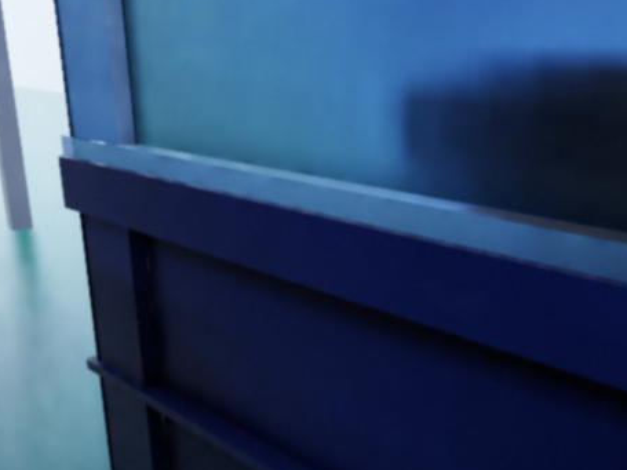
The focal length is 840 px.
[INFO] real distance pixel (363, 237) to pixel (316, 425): 72 mm
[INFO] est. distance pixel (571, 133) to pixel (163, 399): 194 mm
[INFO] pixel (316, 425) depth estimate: 246 mm
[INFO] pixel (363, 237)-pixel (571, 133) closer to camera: pixel (571, 133)
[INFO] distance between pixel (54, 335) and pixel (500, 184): 743 mm
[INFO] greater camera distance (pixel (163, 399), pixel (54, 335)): pixel (54, 335)
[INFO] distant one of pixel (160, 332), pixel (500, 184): pixel (160, 332)
